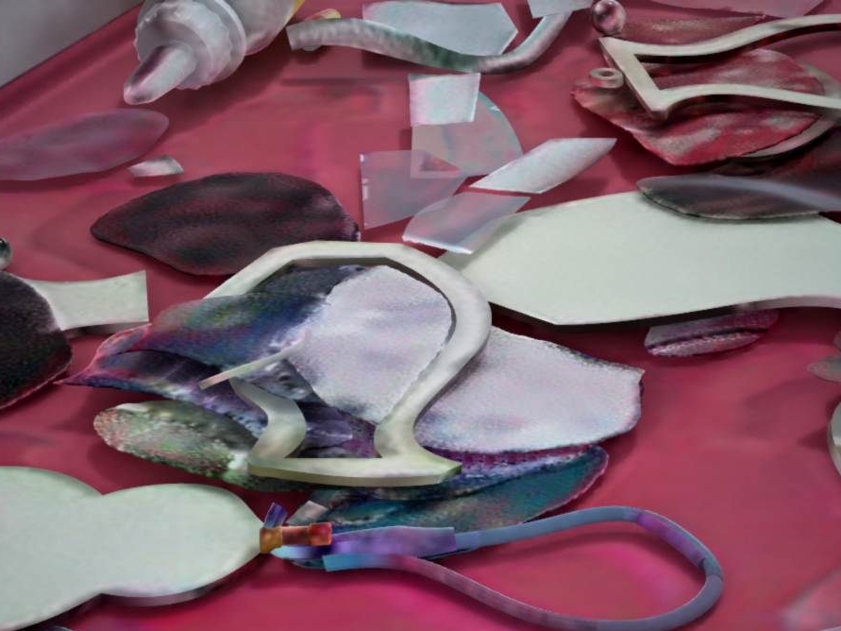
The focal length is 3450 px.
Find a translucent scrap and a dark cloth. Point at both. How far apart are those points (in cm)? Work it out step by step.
Translucent scrap: pixel (119, 127), depth ~ 99.9 cm
Dark cloth: pixel (225, 240), depth ~ 93.1 cm
Offset in the image plane ~ 4.9 cm
Depth offset = 99.9 - 93.1 = 6.8 cm
Total distance = sqrt(offset in the image plane**2 + depth offset**2) = sqrt(4.9**2 + 6.8**2) = 8.4 cm
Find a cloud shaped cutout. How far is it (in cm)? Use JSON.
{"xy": [93, 554], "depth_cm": 79.0}
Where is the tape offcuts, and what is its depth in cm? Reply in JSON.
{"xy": [442, 133], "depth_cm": 98.4}
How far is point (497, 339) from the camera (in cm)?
87.1
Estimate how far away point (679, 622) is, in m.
0.759
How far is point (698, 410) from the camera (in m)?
0.845
